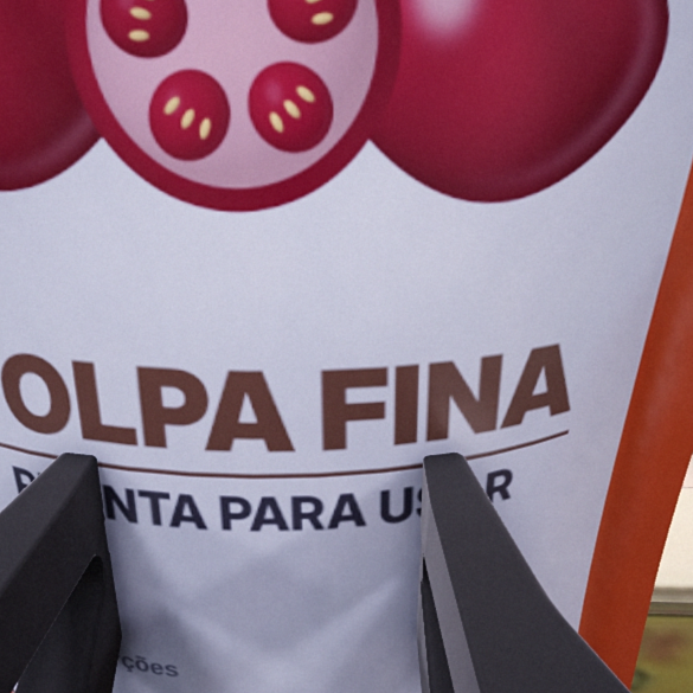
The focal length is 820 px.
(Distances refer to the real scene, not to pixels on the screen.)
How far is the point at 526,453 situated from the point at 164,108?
53 millimetres

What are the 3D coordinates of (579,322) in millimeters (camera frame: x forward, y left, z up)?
(86, -25, 3)

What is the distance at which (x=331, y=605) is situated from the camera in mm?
93

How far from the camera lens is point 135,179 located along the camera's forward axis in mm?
77

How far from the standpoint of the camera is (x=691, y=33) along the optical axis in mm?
77

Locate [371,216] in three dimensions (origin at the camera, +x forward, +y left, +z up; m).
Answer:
(0.077, -0.002, 0.012)

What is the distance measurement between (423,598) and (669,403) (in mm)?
38

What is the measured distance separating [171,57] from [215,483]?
4.3cm

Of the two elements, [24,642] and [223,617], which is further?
[223,617]

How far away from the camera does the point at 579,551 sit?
10.6 cm

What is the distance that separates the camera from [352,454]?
0.280 ft

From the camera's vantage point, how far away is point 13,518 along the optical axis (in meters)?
0.08

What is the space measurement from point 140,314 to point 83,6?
2.9cm

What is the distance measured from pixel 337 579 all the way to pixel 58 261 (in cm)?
4.5

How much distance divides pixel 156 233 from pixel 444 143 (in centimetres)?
2.9

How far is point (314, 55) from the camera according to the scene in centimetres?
7.4

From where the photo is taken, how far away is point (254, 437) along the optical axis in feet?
0.28

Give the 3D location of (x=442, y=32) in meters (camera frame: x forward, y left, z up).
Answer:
(0.074, -0.009, 0.028)

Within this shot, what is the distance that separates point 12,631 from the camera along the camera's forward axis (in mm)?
68

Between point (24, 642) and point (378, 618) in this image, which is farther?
point (378, 618)
